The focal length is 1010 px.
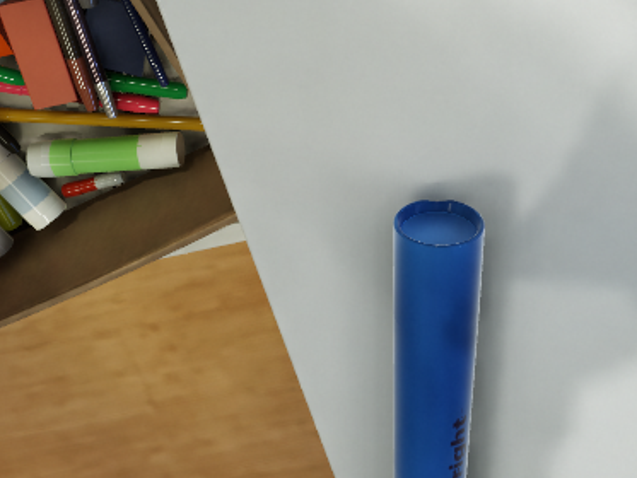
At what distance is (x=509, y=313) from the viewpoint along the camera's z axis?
24.6cm

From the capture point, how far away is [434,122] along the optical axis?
0.716 feet

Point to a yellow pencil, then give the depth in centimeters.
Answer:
[181, 120], 51.5 centimeters

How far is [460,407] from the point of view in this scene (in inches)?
9.51

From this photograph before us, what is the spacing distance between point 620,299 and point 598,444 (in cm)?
4.9

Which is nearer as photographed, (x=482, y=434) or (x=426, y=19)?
(x=426, y=19)

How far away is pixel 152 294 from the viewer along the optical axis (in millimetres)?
1178

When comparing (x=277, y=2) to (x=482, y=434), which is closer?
(x=277, y=2)

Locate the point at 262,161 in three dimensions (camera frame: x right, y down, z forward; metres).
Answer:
(-0.013, -0.017, 0.226)

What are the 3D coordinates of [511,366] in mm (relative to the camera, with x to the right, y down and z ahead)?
(49, 32, 255)

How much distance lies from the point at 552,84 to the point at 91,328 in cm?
105.9

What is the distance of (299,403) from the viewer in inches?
49.61

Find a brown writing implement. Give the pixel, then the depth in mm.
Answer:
(79, 75), 493 mm

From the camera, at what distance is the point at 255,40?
21.1cm

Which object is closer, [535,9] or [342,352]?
[535,9]

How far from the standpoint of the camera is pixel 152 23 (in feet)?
1.339

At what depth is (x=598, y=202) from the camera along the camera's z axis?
0.227 m

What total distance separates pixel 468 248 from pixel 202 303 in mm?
982

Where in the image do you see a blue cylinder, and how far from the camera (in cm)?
[427, 369], 23.3 cm

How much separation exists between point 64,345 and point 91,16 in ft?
2.641
